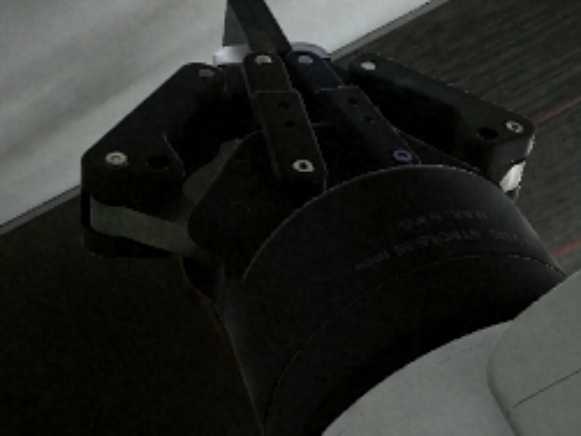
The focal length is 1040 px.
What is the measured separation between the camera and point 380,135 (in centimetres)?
26.9

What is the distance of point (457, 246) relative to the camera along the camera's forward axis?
0.673 ft

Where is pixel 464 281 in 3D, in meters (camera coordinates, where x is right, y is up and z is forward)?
(0.033, -0.012, 0.198)

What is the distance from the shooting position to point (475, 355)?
0.577 ft

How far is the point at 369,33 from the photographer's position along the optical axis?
53.16 inches

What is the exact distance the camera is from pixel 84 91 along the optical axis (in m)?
0.713

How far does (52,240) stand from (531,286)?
1294mm

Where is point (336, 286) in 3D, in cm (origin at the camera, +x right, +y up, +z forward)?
(0.9, -1.3, 20.6)

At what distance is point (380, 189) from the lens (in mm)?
219

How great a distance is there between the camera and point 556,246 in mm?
1467

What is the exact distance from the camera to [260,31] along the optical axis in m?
0.318

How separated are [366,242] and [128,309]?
4.149ft

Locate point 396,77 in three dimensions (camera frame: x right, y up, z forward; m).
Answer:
(0.031, 0.041, 0.301)

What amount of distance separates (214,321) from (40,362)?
0.231 metres

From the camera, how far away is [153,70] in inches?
30.45
